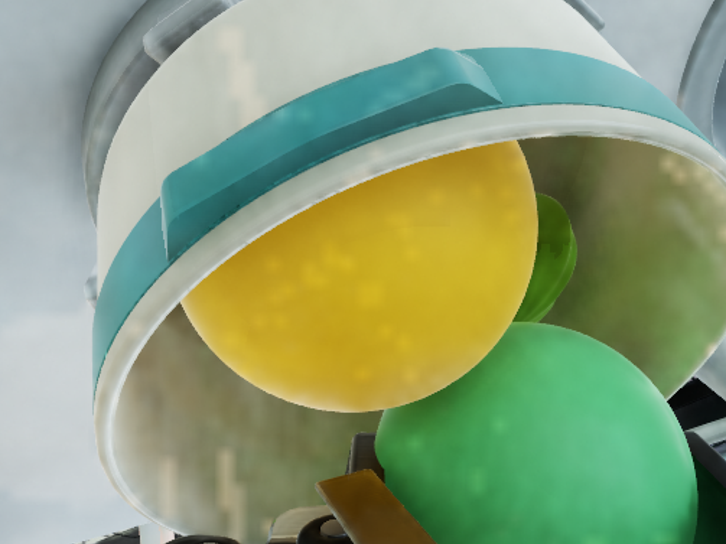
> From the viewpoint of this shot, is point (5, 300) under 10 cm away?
No
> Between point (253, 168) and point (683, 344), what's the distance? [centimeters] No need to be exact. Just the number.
11
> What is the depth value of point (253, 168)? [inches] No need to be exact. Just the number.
4
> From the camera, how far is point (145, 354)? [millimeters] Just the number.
167
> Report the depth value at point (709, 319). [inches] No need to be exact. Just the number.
6
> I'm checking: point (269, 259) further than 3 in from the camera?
Yes
